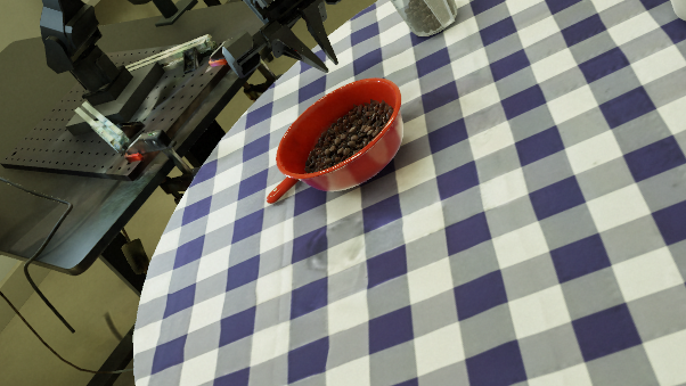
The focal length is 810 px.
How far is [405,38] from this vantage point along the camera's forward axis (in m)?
1.095

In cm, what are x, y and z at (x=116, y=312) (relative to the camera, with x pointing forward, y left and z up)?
(243.2, 68.5, -36.2)

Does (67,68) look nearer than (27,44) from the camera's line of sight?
Yes

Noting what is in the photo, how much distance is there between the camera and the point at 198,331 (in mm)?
861

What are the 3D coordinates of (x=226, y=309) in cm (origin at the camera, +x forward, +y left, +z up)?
(86.5, 12.6, -12.5)

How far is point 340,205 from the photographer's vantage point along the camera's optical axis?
89.4cm

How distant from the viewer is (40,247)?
112.0 cm

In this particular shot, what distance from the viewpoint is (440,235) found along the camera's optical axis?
2.538 ft

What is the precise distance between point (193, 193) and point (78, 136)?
0.368 metres

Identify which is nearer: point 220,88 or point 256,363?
point 256,363

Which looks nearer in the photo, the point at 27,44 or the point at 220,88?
the point at 220,88

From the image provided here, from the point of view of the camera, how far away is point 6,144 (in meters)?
1.563

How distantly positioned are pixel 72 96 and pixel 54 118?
0.064 m

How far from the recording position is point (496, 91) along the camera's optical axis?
0.896 m

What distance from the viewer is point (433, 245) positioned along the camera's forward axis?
76.8 cm

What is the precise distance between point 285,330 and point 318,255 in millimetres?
96

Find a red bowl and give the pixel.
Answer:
[305,140]

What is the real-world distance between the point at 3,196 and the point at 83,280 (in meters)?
1.373
